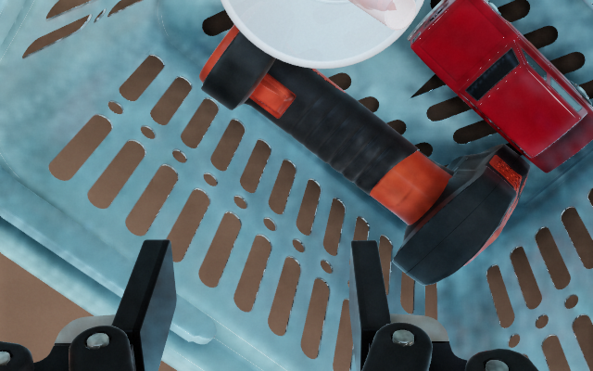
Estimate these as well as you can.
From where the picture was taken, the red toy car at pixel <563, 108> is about 0.342 meters away.
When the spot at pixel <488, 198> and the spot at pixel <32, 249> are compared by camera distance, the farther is the spot at pixel <488, 198>.
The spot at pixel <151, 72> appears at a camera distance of 0.409 meters.
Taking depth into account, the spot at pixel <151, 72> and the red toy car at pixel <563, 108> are 0.235 meters apart.
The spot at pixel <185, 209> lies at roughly 0.455 meters from the camera.
